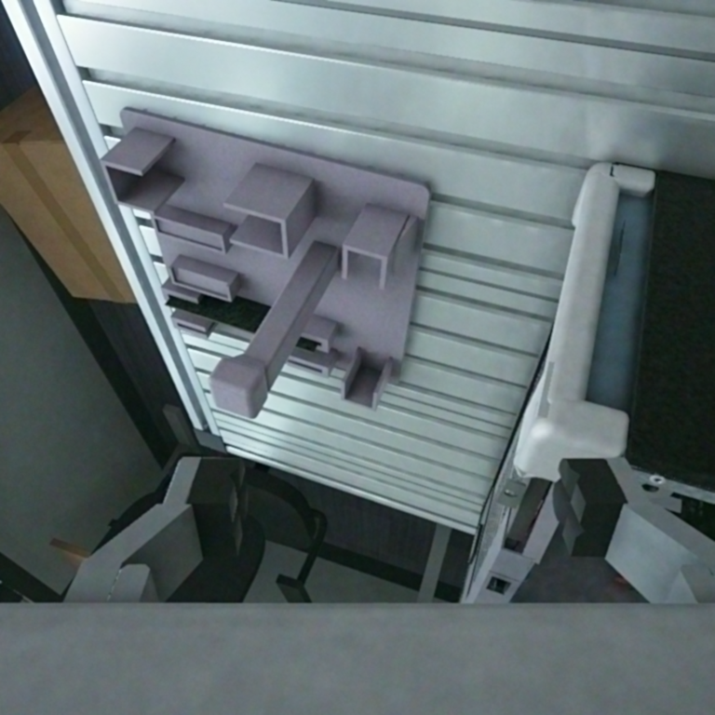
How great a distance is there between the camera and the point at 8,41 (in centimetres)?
141.7

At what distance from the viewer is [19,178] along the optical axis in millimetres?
1312

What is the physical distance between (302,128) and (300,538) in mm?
1808

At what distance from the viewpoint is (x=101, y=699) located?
0.085m

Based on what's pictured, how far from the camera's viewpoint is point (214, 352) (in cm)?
61.1

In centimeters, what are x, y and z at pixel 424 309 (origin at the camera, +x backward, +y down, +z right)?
(-43.8, -3.5, 5.0)

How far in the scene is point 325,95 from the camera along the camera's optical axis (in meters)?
0.333

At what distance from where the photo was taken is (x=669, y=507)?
411 millimetres

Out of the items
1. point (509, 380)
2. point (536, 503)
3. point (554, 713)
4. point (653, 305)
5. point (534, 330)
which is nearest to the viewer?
point (554, 713)

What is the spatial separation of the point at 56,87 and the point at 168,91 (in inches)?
3.43

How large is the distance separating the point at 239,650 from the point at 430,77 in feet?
0.952

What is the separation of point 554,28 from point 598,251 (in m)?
0.103

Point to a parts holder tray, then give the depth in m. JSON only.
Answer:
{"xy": [317, 267], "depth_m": 0.399}

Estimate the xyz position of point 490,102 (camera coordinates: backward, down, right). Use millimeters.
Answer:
(-303, -130, 68)

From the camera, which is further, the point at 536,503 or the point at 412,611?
the point at 536,503

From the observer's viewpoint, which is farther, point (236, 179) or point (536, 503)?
point (236, 179)

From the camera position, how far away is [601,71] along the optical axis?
0.897ft

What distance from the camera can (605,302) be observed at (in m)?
0.251
